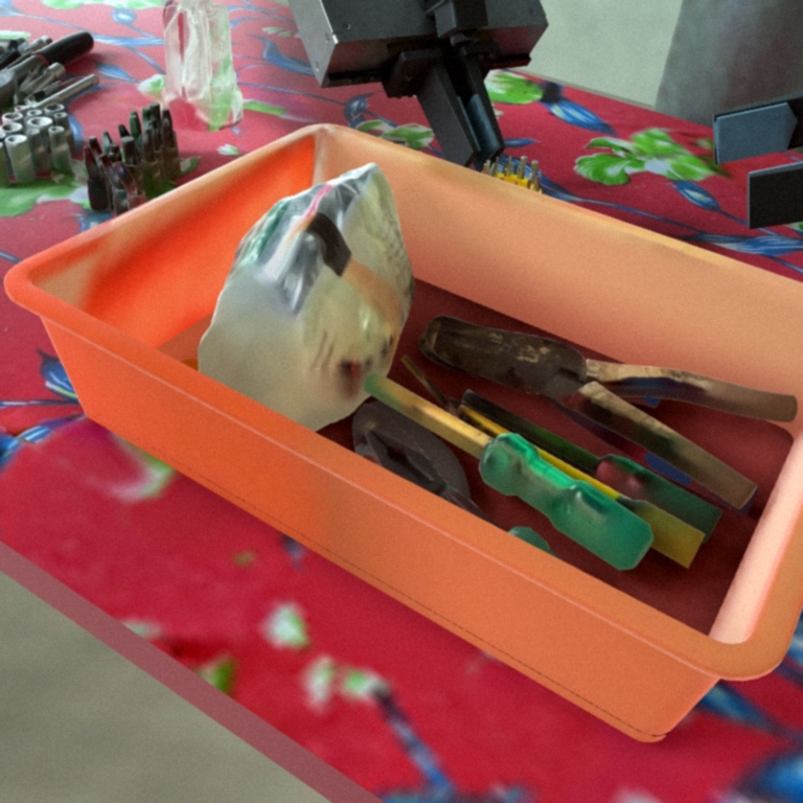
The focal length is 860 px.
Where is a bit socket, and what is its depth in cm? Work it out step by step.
Location: (94, 177)
Edge pixels: (90, 150), (100, 210)
Span in pixels = sqrt((100 - 90)**2 + (210 - 150)**2) = 61 px
Actual span ~ 3.4 cm
Depth = focal length * actual span / span in pixels = 860 * 3.4 / 61 = 47.9 cm
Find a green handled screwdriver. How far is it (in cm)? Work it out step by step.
Location: (514, 462)
Edge pixels: (373, 373), (645, 554)
Span in pixels = sqrt((645 - 373)**2 + (554 - 373)**2) = 327 px
Actual span ~ 13.0 cm
Depth = focal length * actual span / span in pixels = 860 * 13.0 / 327 = 34.2 cm
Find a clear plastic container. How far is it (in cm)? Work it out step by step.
Location: (204, 107)
Edge pixels: (166, 65), (233, 65)
Span in pixels = 233 - 166 = 67 px
Actual span ~ 4.4 cm
Depth = focal length * actual span / span in pixels = 860 * 4.4 / 67 = 56.5 cm
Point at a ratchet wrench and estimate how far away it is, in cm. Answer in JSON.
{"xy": [9, 86], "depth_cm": 58.8}
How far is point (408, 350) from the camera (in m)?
0.40
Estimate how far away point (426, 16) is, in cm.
53.0
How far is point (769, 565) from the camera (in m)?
0.25
